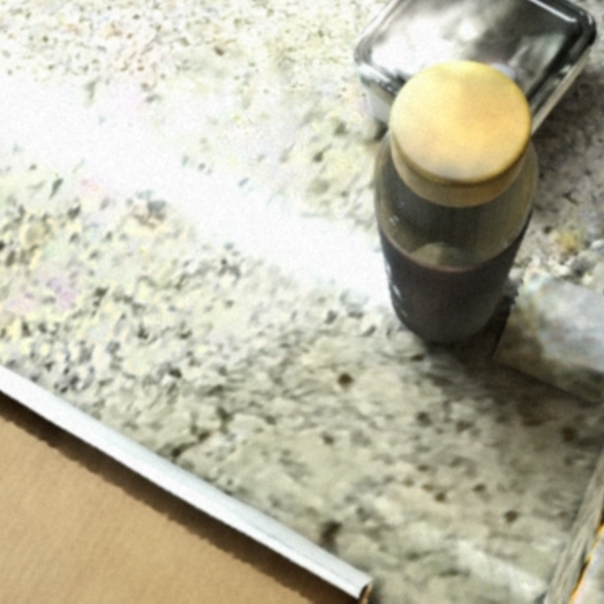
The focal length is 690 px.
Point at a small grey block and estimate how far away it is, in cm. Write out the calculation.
Position in the image: (548, 321)
Endpoints: (543, 380), (581, 286)
Size in the image = sqrt((581 - 543)^2 + (380 - 286)^2) = 101 px
Actual size ≈ 6.5 cm
Distance = focal length * actual size / size in the image = 690 * 6.5 / 101 = 44.4 cm
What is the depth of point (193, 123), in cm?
50.9
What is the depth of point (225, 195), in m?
0.489
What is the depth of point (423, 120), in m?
0.242
